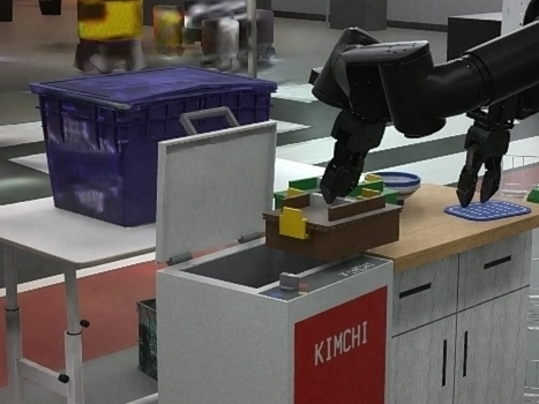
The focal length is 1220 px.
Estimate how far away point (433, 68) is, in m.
1.71
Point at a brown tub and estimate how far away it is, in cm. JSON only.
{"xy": [294, 239], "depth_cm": 209.7}
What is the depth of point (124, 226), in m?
3.00
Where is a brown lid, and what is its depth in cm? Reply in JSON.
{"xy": [326, 219], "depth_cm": 208.1}
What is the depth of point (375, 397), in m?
2.18
